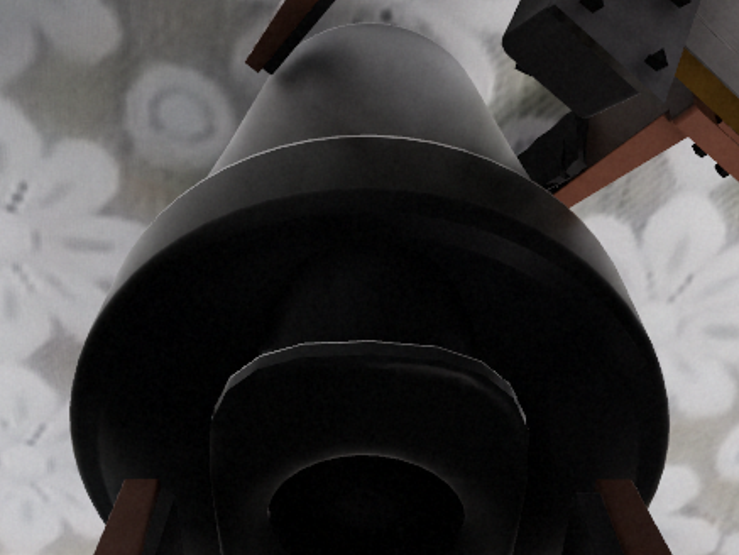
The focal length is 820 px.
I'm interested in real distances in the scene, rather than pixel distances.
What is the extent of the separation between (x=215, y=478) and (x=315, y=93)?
0.319 ft

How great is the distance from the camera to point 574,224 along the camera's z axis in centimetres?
11.9

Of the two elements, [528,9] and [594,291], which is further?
[528,9]

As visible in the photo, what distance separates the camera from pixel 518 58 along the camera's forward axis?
15.0 centimetres

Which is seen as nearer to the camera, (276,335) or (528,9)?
(276,335)

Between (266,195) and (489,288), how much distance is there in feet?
0.10

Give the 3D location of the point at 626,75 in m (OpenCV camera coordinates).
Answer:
(0.044, -0.035, 0.141)

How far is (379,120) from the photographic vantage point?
5.43 inches

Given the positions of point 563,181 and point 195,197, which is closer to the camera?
point 195,197

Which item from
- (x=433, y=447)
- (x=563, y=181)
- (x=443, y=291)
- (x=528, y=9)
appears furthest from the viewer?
(x=563, y=181)

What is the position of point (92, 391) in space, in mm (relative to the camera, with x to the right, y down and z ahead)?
(-40, 16, 117)

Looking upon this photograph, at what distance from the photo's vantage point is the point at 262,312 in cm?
10.4

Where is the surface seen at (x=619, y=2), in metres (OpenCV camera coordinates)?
(0.043, -0.048, 0.142)

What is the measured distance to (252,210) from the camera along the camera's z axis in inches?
4.08

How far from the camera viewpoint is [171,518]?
9.6 centimetres

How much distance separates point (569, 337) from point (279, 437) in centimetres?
4.7

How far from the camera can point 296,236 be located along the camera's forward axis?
0.10 meters

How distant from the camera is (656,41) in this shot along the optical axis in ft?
0.47

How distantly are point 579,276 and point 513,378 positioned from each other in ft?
0.05

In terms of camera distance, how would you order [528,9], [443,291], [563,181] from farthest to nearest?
1. [563,181]
2. [528,9]
3. [443,291]

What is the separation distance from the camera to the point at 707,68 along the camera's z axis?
17.2cm

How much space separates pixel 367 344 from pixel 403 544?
0.104ft
